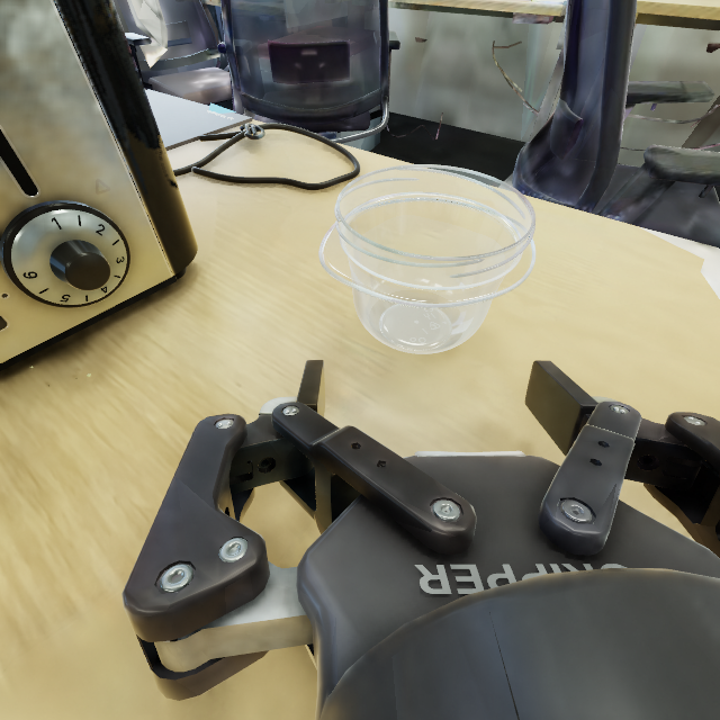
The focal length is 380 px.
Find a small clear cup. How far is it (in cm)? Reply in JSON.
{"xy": [397, 264], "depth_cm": 14.7}
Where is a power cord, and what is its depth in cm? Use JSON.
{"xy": [242, 135], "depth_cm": 40.4}
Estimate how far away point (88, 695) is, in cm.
11.5
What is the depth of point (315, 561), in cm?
7.2
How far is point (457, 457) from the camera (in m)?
0.100
